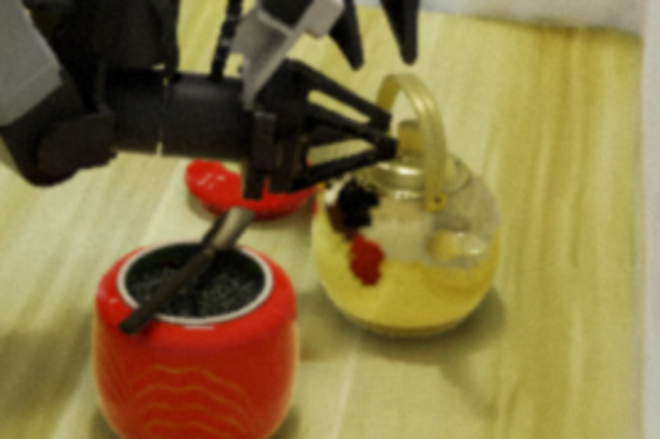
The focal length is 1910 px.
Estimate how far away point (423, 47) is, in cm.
168.5
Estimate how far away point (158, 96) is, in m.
1.22
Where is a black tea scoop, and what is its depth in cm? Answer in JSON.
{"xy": [241, 217], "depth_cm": 121.5}
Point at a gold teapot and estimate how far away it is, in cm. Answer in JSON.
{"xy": [396, 280], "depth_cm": 125.3}
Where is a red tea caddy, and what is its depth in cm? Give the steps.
Position in the image: (170, 393)
Opposite edges: (91, 349), (298, 349)
Size in pixels = 298 - 91 = 207 px
Actual size ~ 12.6 cm
Depth = focal length * actual size / size in pixels = 1910 * 12.6 / 207 = 116.3 cm
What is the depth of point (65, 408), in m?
1.21
